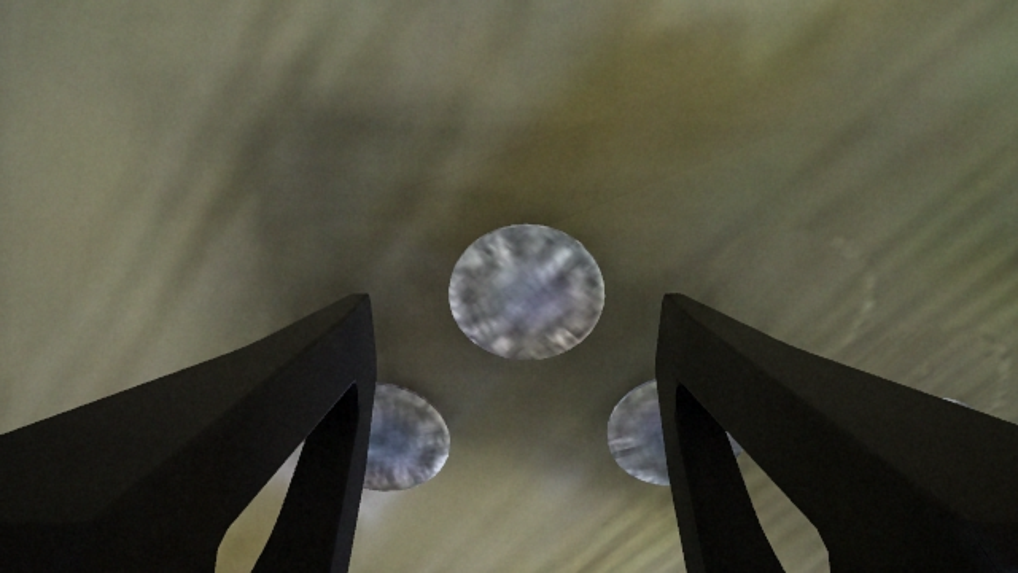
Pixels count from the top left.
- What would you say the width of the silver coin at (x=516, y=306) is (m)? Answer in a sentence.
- To grasp the silver coin at (x=516, y=306), the gripper must open about 0.025 m.
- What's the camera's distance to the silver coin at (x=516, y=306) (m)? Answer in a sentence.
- The distance between the camera and the silver coin at (x=516, y=306) comes out to 0.132 m.
